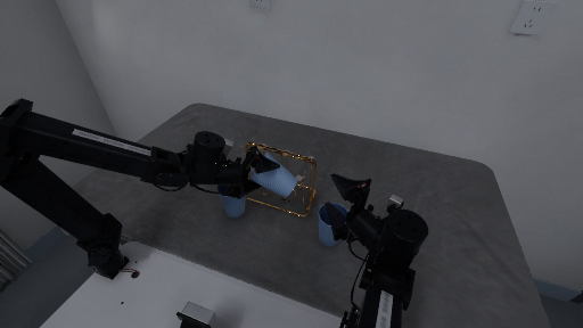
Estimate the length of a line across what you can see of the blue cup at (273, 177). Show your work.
Physical size ≈ 6.8 cm
Opposite edges: (267, 188), (282, 166)
Apparent size = √((282 - 267)² + (188 - 166)²) = 27 px
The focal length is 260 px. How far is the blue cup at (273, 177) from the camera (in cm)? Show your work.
Distance = focal length × physical size / apparent size = 260 × 6.8 / 27 = 65.5 cm
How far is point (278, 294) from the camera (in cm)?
63.8
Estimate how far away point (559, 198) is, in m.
1.091
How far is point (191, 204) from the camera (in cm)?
84.4
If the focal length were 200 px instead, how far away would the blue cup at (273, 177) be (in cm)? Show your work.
Distance = focal length × physical size / apparent size = 200 × 6.8 / 27 = 50.4 cm
